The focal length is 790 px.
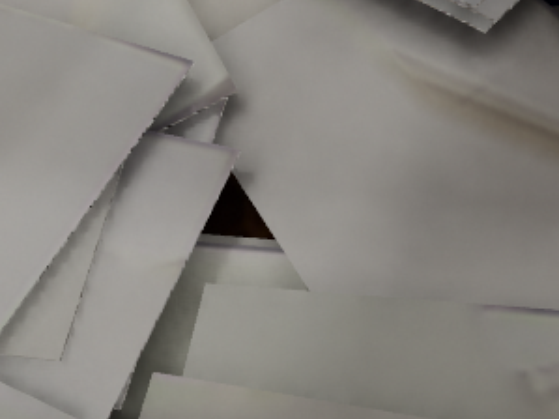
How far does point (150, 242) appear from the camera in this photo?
0.20 metres

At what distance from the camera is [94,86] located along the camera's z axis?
0.22 m

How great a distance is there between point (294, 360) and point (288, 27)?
10.7cm

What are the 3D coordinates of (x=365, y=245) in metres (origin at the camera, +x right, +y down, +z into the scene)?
(0.021, 0.009, 0.194)

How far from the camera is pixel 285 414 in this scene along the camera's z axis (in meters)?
0.17

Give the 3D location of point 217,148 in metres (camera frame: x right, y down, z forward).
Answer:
(-0.017, -0.016, 0.208)

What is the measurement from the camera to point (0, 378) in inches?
7.35

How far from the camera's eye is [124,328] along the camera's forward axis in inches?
7.33

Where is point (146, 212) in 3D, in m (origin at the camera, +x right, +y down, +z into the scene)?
(-0.035, 0.001, 0.203)

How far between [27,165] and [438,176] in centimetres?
11.0

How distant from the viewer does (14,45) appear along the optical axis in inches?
9.47

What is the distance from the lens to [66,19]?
0.25m

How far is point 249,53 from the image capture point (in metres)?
0.24

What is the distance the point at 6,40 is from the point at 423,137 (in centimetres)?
13.3

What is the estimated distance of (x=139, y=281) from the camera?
192 mm
